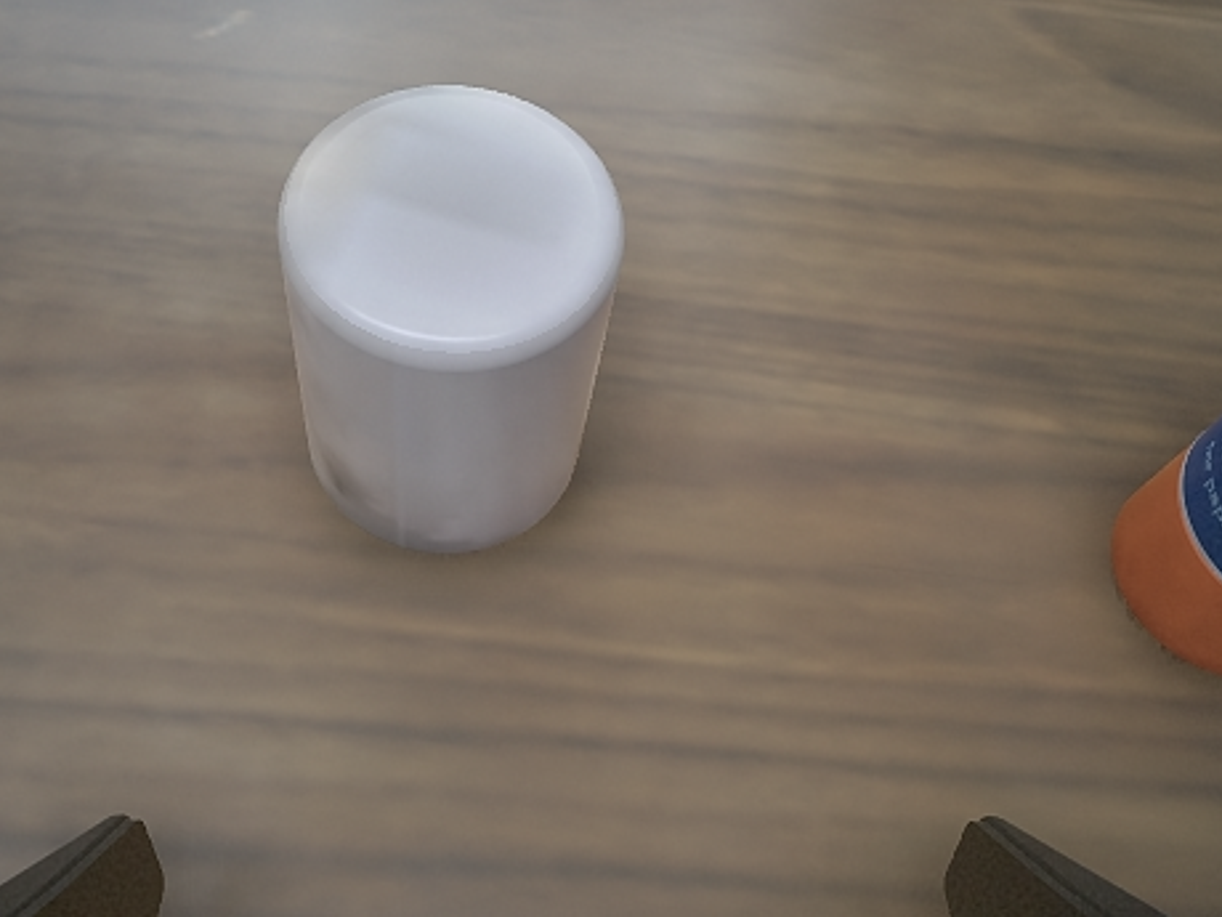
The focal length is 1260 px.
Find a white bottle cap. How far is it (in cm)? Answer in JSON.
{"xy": [466, 232], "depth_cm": 11.6}
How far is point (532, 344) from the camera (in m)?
0.113
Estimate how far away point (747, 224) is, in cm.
17.6
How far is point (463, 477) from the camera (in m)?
0.131
